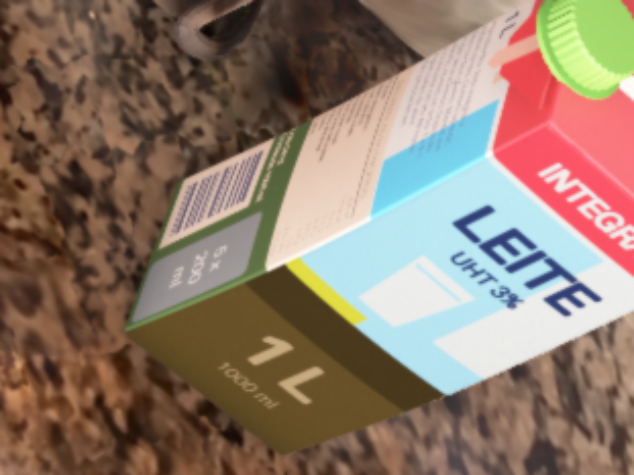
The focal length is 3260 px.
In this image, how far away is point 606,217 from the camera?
0.998 m

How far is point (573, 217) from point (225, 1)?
22.3 centimetres

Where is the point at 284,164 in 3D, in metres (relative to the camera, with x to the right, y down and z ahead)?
(-0.011, -0.025, 1.100)

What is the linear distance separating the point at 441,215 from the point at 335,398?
11.3 centimetres

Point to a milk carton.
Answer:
(276,245)

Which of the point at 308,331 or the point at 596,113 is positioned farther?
the point at 308,331

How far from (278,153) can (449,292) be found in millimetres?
97

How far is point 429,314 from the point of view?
1.056 m

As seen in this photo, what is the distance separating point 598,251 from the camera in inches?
39.81

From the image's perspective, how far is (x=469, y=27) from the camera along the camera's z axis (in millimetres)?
1188

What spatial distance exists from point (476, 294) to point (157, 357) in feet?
0.433

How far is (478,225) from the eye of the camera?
1.016 m

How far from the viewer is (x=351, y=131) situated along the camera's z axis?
107.6 centimetres

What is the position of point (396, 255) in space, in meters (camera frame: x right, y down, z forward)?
(0.025, 0.006, 1.038)

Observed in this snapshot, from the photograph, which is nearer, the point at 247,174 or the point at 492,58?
the point at 492,58

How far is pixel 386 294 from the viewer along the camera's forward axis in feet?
3.457

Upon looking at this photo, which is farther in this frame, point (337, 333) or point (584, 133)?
point (337, 333)

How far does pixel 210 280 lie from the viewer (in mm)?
1089
